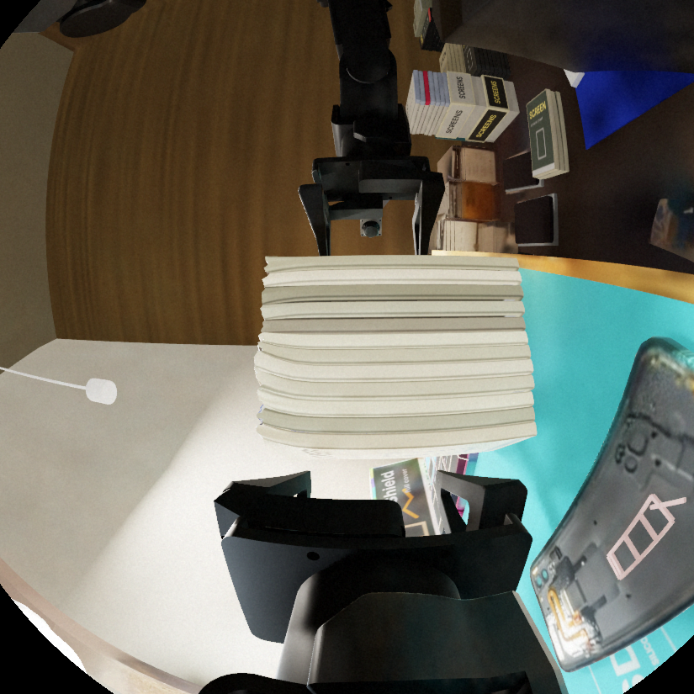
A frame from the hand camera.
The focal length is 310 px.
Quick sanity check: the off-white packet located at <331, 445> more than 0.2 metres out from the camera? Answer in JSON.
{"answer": false}
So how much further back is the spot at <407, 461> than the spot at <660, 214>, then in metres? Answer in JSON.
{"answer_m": 0.289}
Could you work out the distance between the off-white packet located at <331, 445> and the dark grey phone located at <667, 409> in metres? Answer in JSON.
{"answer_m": 0.153}
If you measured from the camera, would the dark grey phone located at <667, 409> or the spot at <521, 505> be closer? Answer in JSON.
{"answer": "dark grey phone located at <667, 409>"}
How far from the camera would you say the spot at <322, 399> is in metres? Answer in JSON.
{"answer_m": 0.175}
